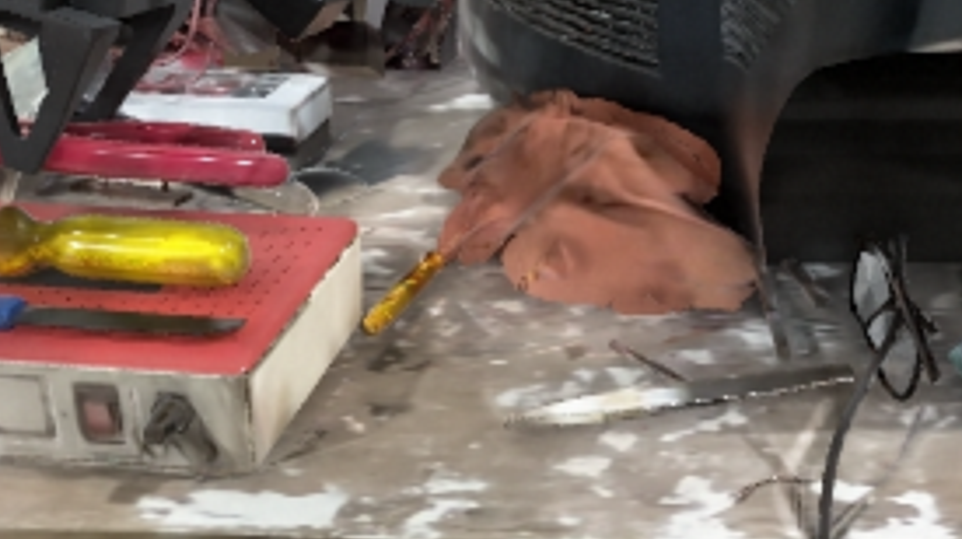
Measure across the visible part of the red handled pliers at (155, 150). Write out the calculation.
Real span ~ 9.5 cm
Opposite edges: (56, 145), (283, 158)
Span in pixels = sqrt((283 - 56)**2 + (158 - 145)**2) = 227 px
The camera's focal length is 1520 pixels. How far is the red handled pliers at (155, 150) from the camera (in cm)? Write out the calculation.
Depth = focal length * real span / span in pixels = 1520 * 9.5 / 227 = 63.6 cm
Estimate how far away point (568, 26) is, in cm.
78.8
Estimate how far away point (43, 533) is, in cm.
52.2
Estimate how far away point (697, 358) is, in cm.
65.4
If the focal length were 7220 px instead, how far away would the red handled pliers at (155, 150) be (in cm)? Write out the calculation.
Depth = focal length * real span / span in pixels = 7220 * 9.5 / 227 = 302.2 cm
